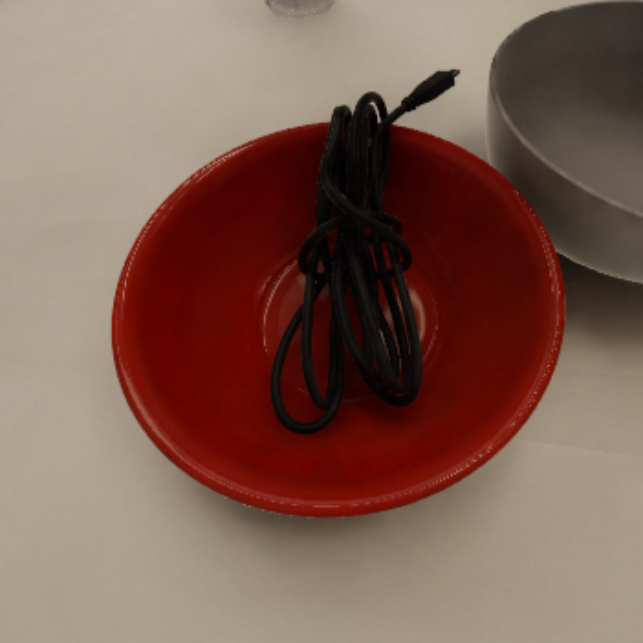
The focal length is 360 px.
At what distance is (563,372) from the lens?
0.495ft

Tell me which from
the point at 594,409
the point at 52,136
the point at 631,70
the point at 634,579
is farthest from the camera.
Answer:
the point at 52,136

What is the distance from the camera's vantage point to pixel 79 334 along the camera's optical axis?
19.9cm

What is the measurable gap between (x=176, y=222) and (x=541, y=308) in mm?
147

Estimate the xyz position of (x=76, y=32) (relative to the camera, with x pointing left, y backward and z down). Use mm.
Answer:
(221, -337, -270)

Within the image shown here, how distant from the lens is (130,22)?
33.4 centimetres

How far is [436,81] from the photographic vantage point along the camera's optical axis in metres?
0.145

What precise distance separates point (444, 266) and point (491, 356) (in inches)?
2.23

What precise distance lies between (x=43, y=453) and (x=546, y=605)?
0.668ft

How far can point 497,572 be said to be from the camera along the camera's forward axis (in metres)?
0.130

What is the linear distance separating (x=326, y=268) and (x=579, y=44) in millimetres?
206

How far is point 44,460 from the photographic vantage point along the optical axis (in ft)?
0.575

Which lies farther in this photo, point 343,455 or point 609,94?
point 609,94

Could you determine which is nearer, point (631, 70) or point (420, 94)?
point (420, 94)

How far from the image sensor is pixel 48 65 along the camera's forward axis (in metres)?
0.316

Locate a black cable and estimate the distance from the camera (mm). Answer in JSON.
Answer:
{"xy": [365, 171], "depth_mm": 132}

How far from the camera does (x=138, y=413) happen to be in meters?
0.120

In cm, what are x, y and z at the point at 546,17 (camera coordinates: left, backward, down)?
(-12.2, -15.9, -16.5)
